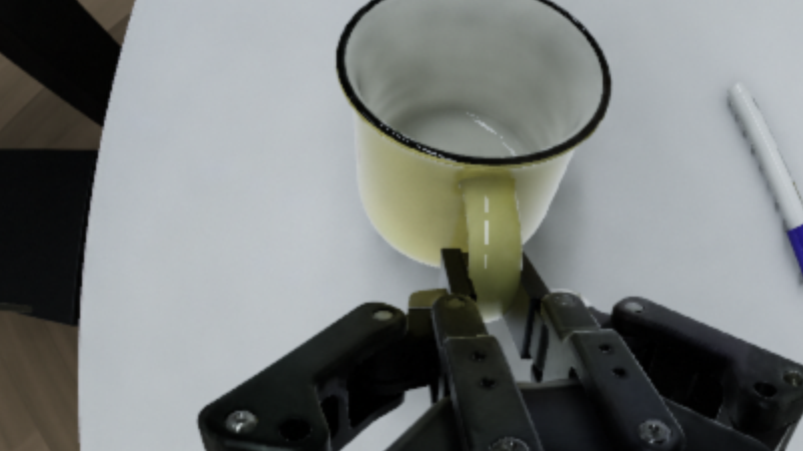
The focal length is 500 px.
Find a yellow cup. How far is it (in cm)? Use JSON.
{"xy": [479, 125], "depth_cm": 24.8}
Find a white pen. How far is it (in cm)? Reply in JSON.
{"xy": [737, 95], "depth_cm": 25.1}
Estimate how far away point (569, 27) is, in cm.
18.1
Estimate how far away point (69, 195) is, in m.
0.523
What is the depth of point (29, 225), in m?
0.512
